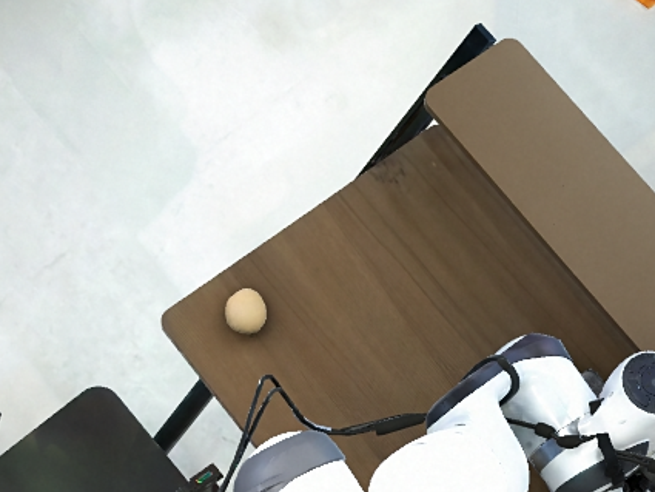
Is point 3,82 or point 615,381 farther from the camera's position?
point 3,82

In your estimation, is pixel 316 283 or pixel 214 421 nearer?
pixel 316 283

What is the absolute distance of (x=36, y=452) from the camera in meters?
2.388

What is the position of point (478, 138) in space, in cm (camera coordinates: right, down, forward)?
(18.1, -12.9, 251.3)

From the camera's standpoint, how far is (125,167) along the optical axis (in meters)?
3.378

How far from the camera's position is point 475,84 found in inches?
100.08

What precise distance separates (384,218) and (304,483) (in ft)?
2.517

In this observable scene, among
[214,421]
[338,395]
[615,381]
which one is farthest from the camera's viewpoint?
[214,421]

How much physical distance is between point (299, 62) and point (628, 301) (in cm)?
116.7

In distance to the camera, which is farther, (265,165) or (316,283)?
(265,165)

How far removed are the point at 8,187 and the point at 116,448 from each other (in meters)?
1.044

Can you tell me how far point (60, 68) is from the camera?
11.282 ft

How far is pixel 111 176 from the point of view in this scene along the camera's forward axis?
11.058ft

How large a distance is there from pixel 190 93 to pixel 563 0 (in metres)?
0.657

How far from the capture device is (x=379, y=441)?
2490 millimetres

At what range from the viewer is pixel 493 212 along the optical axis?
8.588 feet

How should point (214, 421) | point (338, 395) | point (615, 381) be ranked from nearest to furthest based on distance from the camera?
point (615, 381), point (338, 395), point (214, 421)

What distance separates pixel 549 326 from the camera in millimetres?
2562

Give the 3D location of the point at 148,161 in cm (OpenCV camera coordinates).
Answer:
(-29.1, -13.8, 338.6)

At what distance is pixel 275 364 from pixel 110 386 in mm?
768

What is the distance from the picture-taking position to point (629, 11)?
3.557 meters

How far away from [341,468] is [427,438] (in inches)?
3.59

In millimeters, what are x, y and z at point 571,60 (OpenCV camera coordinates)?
(408, -310, 3513)
